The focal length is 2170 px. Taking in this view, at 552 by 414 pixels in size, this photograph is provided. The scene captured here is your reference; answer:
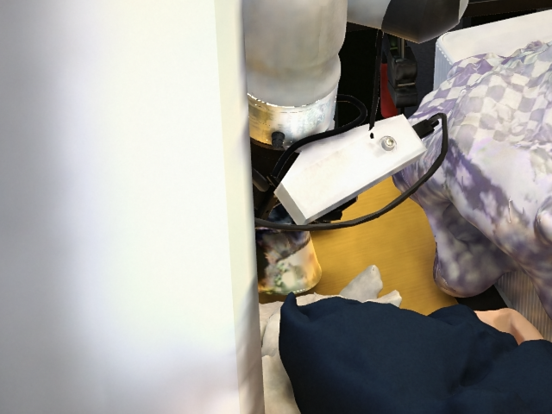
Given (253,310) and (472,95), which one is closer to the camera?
(253,310)

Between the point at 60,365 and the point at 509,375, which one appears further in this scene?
the point at 509,375

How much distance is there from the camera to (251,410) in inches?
45.87

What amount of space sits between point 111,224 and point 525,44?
0.985 meters

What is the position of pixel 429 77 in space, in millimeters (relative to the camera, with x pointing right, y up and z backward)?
(256, 217, -3621)

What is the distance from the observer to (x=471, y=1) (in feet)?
7.079

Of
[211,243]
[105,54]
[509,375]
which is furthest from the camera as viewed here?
[509,375]

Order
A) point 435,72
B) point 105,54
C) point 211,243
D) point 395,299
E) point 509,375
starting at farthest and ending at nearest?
point 435,72 → point 395,299 → point 509,375 → point 211,243 → point 105,54

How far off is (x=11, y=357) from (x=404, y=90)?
44.71 inches

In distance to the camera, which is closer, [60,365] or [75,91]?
[75,91]

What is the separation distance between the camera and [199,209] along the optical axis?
1068 millimetres

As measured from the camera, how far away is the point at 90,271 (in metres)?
1.064

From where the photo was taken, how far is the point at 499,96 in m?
1.846

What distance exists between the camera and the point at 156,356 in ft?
3.637

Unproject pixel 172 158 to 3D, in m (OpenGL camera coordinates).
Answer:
(-0.050, 0.024, -1.045)

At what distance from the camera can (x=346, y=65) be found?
3.213 m

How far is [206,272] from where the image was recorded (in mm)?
1091

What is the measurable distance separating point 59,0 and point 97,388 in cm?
22.7

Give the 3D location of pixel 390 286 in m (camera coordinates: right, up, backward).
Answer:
(0.102, -0.072, -1.943)

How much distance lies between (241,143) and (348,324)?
0.616 m

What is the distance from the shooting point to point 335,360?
1.665m

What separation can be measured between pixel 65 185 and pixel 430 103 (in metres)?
0.919

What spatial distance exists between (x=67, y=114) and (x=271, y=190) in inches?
33.22
